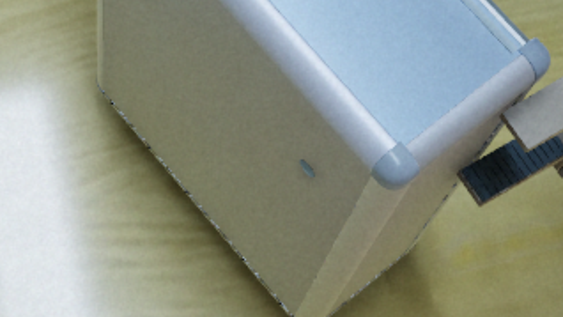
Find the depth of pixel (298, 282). About 75.4 cm.
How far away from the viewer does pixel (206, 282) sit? About 83.4 cm.
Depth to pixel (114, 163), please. About 85.2 cm.
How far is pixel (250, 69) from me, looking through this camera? About 61.1 cm.
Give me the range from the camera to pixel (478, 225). About 87.6 cm.
